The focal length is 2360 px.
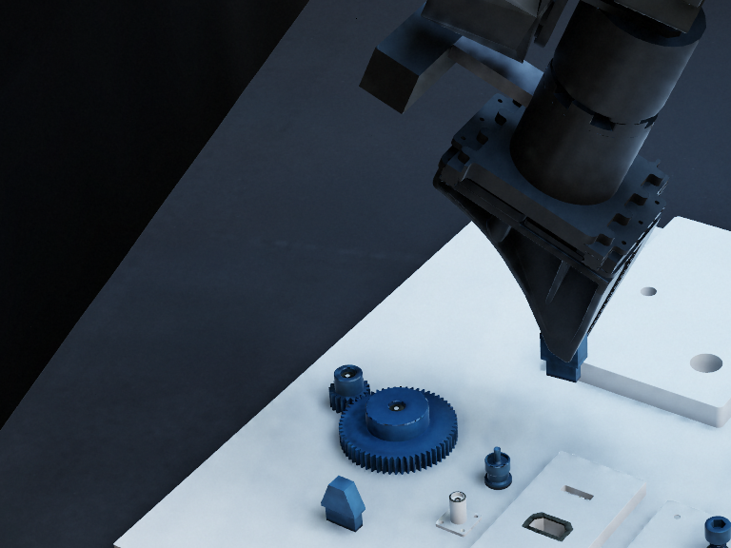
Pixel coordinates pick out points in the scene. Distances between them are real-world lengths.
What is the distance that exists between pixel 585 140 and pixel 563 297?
0.348ft

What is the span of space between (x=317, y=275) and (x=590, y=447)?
0.231 metres

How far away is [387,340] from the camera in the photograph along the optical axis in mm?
1308

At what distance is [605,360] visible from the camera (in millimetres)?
1258

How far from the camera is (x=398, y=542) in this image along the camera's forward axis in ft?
3.827

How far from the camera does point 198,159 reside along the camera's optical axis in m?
1.495

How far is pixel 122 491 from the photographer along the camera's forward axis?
1.223 metres

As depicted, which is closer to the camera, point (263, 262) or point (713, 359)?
point (713, 359)

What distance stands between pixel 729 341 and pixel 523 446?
13.2 cm

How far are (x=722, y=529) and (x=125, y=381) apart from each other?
359 mm

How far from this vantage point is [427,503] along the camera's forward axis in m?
1.190

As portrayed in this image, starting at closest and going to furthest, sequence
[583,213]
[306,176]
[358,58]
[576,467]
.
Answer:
[583,213] < [576,467] < [306,176] < [358,58]

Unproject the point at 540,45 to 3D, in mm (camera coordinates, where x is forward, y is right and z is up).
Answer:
(1087, 80, 105)

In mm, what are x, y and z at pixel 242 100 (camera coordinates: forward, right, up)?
(1552, -81, 114)

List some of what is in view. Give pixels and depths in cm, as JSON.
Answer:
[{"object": "small blue stepped cylinder", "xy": [493, 468], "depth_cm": 118.8}, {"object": "small blue upright block", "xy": [346, 502], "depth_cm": 116.5}, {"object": "large blue disc", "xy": [363, 432], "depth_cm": 122.5}]

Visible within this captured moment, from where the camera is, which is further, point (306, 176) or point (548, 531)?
point (306, 176)

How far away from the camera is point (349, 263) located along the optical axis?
138.6cm

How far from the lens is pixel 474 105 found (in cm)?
152.8
